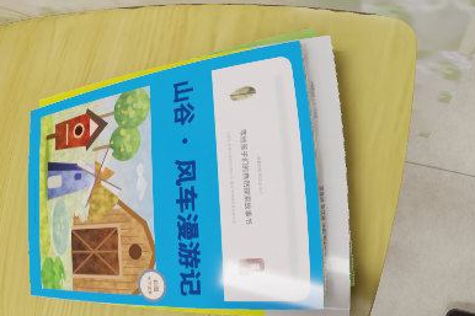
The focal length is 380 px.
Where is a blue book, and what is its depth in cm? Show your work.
Location: (124, 192)
Edges: (168, 69), (178, 307)
Apparent size = √((178 − 168)² + (307 − 69)²) = 238 px
Real size ≈ 15.2 cm
Distance from the camera = focal length × real size ÷ apparent size = 380 × 15.2 ÷ 238 = 24.3 cm
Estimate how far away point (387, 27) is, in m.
0.227
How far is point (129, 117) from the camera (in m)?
0.250
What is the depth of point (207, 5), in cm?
28.8
